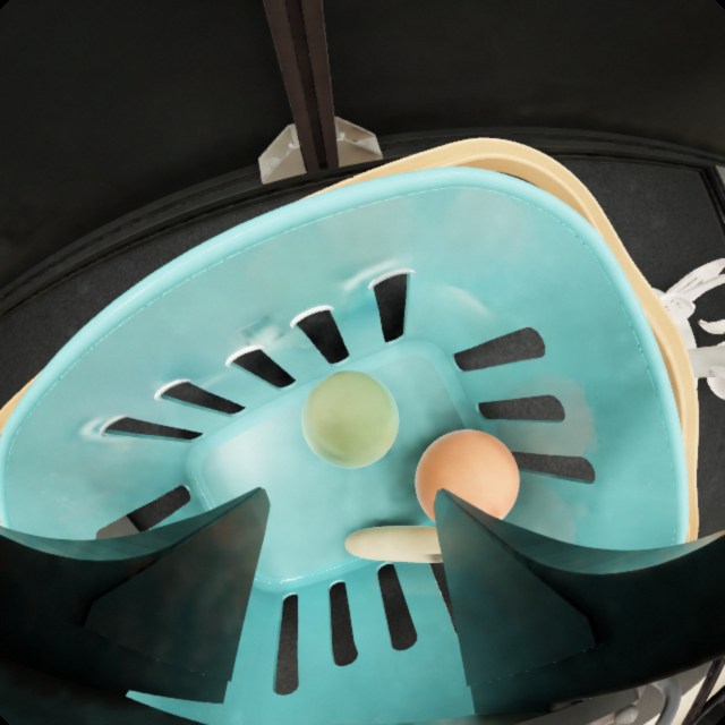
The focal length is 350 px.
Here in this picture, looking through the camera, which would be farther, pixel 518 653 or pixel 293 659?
pixel 293 659

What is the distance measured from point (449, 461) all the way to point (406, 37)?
0.205m

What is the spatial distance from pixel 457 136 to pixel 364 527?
25.9 cm

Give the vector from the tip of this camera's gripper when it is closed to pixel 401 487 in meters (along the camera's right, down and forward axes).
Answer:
(0.027, 0.025, 0.076)

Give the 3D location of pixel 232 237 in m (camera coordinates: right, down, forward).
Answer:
(-0.031, -0.030, 0.077)

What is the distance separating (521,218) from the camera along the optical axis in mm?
87

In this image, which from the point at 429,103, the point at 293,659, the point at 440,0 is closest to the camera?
the point at 440,0

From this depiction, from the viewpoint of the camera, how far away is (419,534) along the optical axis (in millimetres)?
162

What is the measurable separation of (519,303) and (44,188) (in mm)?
263

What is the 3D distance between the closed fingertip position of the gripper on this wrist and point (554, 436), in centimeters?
9.1

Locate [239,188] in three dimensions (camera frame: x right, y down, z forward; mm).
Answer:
(-77, -108, 190)

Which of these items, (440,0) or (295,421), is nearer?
(440,0)

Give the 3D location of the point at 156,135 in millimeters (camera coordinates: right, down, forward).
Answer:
(-111, -123, 137)

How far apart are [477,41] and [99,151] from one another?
0.687 ft

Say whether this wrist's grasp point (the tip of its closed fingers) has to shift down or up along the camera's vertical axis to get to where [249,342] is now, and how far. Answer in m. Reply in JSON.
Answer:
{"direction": "up", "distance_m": 0.057}

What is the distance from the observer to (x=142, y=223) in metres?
0.189

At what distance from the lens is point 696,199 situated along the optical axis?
214mm

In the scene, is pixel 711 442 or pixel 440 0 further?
pixel 711 442

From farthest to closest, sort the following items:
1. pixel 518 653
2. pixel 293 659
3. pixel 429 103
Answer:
pixel 293 659, pixel 429 103, pixel 518 653

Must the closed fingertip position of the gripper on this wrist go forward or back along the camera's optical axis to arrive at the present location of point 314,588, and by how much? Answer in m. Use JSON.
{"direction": "forward", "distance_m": 0.064}

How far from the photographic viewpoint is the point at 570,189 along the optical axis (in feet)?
0.280

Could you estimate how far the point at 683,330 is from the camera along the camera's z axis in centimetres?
19.9

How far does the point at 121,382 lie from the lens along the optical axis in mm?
100

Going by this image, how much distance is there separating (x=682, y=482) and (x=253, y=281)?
14.9cm

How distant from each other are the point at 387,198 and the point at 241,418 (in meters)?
0.157

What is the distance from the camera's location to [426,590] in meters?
0.153

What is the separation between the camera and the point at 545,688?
3.5 centimetres
